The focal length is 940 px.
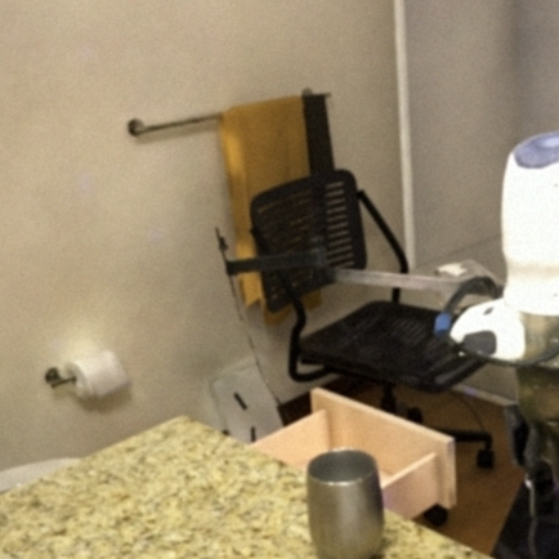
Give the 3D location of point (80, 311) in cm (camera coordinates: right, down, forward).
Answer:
(-53.4, 8.7, 259.6)

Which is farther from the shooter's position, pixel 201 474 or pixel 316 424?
pixel 316 424

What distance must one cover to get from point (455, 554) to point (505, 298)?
0.400m

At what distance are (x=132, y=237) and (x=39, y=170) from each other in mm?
329

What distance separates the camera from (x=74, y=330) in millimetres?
2593

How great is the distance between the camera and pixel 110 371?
2556 mm

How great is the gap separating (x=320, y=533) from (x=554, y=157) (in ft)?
1.702

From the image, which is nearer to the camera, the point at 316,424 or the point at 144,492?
the point at 144,492

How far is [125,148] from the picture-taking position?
8.527 ft

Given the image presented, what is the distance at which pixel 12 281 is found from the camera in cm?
245.4

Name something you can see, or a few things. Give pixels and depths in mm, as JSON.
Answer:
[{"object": "silver metal cup", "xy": [330, 487], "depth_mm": 1002}, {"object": "office chair", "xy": [380, 330], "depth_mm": 2741}, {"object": "toilet paper roll", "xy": [98, 370], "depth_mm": 2540}]

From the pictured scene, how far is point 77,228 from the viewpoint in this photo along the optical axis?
254.8 cm

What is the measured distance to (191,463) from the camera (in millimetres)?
1305

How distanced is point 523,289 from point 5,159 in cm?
188.2

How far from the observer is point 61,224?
2.515m

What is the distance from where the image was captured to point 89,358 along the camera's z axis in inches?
100.87

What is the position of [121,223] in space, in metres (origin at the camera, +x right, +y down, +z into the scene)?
(-0.429, -0.152, 2.632)
